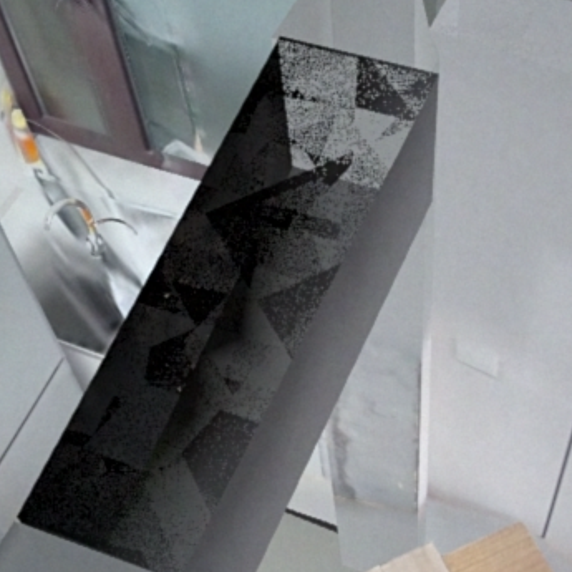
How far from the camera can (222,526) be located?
4.283ft

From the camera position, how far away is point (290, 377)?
1394 mm

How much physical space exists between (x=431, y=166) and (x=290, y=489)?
63.3 cm

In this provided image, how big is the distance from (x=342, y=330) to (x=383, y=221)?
18.6 centimetres

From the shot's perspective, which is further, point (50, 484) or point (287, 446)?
point (287, 446)

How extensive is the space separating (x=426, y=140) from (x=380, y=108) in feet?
0.437

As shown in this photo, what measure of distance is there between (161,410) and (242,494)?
347 millimetres

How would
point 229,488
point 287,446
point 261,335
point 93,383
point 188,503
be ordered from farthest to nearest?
point 261,335 → point 188,503 → point 287,446 → point 93,383 → point 229,488

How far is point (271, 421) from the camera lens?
53.88 inches

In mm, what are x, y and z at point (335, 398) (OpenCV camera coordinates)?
(81, 183, 1671)

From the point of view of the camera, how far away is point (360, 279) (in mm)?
1592

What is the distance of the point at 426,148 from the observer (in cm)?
175.1

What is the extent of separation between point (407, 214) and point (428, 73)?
0.236 meters

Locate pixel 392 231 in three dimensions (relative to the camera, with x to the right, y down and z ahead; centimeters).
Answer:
(17.3, -8.9, 169.3)

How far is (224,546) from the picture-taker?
1337mm

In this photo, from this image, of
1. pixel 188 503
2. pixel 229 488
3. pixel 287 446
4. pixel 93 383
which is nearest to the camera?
pixel 229 488

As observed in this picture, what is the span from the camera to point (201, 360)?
1756 mm

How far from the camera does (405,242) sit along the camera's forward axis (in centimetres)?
181.2

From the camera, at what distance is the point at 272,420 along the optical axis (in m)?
1.374

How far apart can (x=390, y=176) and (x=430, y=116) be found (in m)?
0.187

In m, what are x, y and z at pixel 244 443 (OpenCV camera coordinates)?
(-0.053, 0.200, 1.306)

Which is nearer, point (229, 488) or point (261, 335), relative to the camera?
point (229, 488)

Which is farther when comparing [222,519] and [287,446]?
[287,446]
